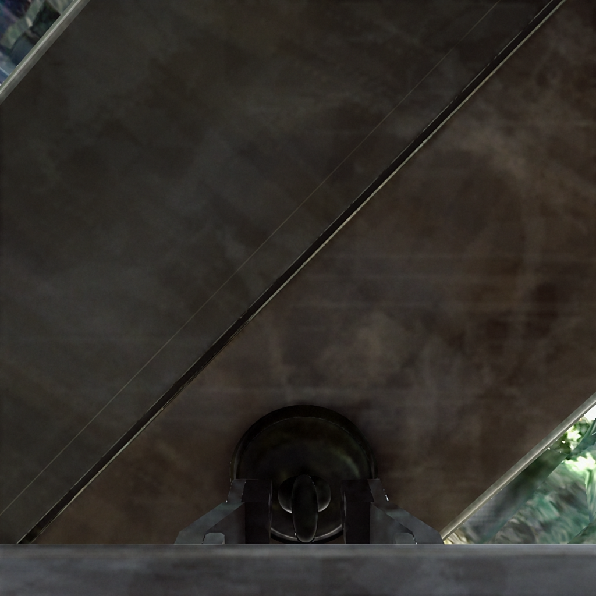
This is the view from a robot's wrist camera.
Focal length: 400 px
> Say the depth of the spot at (467, 179).
0.160 metres
> what depth is the spot at (483, 317) at
0.167 metres
> The spot at (559, 280) — depth?
0.165 metres
> Where along the depth axis is the spot at (176, 511), counting from the camera?
0.177 metres
> What's the 3D distance the spot at (483, 317) to the spot at (215, 331)?
0.112 metres
> Determine the distance from the spot at (467, 179) to the spot at (114, 286).
0.150 metres
> What's the length of the vector from the spot at (559, 280) to the spot at (389, 461)?
0.104 metres
> How far off is the spot at (114, 286) from whoever took this picture?
0.167 metres
